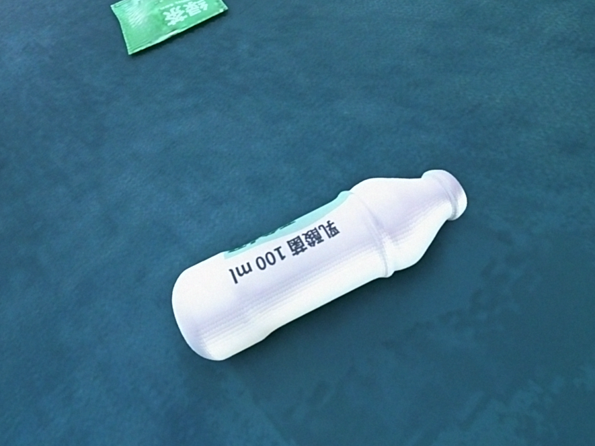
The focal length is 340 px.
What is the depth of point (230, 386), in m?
0.139
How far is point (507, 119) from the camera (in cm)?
17.3
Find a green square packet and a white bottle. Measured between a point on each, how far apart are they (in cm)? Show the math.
Green square packet: pixel (193, 0), depth ≈ 28.8 cm
White bottle: pixel (208, 320), depth ≈ 11.7 cm
Gap across the image ≈ 21.7 cm
Depth gap = 28.8 - 11.7 = 17.1 cm
Total distance = sqrt(gap across the image^2 + depth gap^2) = sqrt(21.7^2 + 17.1^2) = 27.6 cm
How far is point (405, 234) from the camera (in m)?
0.120
